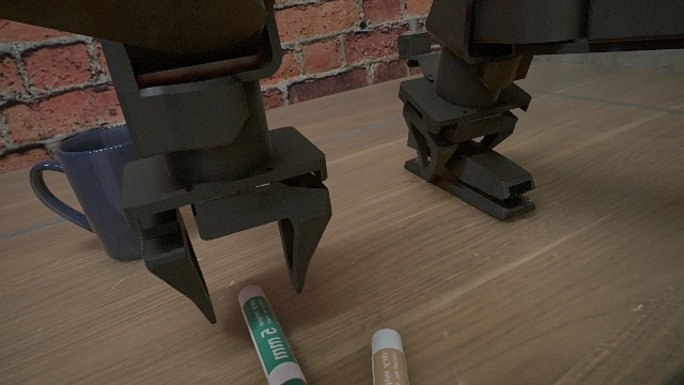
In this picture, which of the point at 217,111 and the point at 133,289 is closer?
the point at 217,111

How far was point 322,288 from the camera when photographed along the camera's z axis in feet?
1.041

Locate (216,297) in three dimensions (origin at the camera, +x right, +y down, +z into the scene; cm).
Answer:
(-9.2, 7.7, 32.1)

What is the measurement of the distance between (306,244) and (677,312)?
0.722 ft

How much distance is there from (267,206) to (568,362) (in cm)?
17.9

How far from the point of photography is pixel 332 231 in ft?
1.280

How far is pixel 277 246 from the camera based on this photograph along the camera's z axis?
378 mm

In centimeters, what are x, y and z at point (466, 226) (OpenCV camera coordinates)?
(10.5, 2.8, 37.2)

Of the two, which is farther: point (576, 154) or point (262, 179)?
point (576, 154)

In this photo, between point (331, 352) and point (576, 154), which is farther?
point (576, 154)

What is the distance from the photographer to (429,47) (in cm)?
44.4

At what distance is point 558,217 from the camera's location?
0.368 m

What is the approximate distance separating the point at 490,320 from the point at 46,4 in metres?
0.260

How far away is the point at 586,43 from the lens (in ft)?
0.874

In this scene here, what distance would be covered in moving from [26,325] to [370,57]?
78.0cm

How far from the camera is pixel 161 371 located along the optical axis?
0.858 ft

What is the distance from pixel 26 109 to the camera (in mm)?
660
